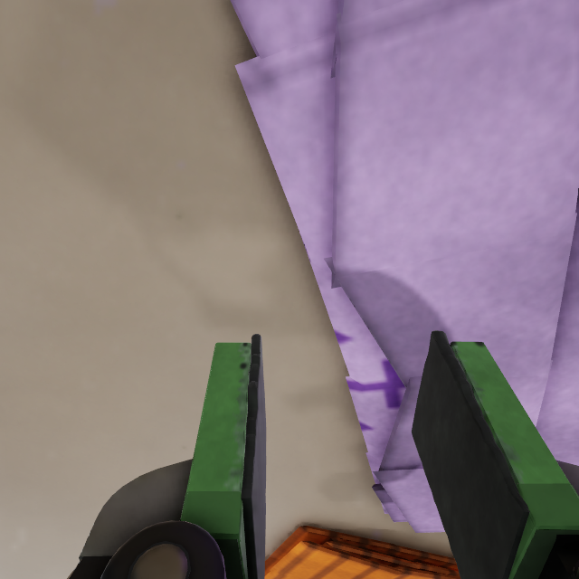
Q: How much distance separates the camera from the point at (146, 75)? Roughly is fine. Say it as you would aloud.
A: twelve centimetres
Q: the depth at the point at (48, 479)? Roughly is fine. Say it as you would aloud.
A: thirty-one centimetres
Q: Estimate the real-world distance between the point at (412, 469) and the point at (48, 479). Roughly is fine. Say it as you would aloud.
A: twenty-six centimetres
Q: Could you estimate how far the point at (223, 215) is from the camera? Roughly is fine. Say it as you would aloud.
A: fifteen centimetres
